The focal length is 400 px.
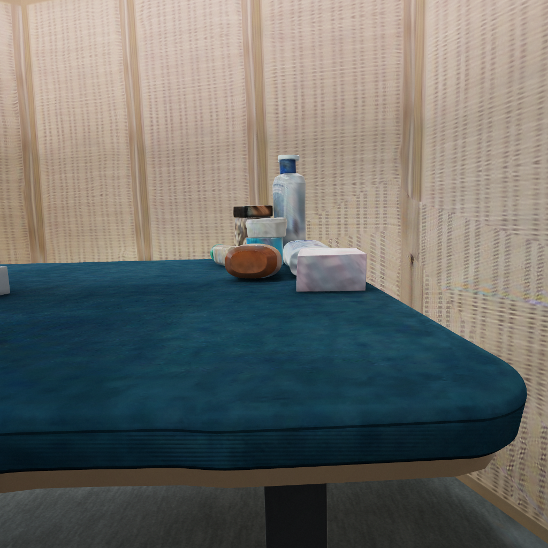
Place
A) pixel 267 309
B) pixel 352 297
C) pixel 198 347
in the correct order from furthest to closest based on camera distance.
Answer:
pixel 352 297, pixel 267 309, pixel 198 347

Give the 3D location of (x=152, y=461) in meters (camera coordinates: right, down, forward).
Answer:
(-0.049, 0.076, 0.161)

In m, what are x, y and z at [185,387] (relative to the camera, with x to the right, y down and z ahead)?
(-0.039, 0.051, 0.177)

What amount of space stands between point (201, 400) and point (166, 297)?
25.3cm

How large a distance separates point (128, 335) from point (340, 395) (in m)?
0.160

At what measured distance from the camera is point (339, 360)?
0.677 ft

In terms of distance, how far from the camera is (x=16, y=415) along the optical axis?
15.9 cm

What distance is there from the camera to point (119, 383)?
18.3 centimetres

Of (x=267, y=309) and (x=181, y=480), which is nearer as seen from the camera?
(x=181, y=480)

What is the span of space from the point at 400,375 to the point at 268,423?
68 mm

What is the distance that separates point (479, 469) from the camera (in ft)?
0.580

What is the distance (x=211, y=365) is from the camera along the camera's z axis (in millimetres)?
204

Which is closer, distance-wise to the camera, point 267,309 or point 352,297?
point 267,309

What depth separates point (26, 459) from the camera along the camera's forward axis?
16.1cm

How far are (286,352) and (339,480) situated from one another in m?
0.071

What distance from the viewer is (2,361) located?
0.218 metres

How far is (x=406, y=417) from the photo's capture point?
157 millimetres
